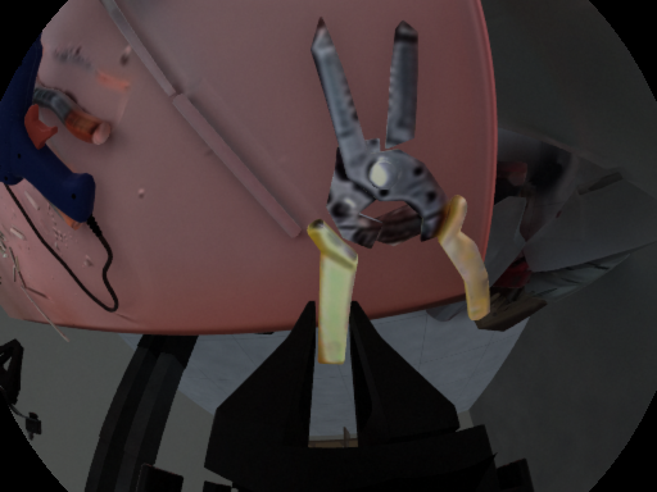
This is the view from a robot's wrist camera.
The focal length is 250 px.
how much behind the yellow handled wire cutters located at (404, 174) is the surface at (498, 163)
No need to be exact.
The surface at (498, 163) sits 0.24 meters further back.
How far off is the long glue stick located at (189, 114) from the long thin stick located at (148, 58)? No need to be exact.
approx 0.04 meters
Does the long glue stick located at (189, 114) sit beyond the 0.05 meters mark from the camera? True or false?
true
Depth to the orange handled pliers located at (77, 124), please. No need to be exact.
Looks like 0.07 meters.
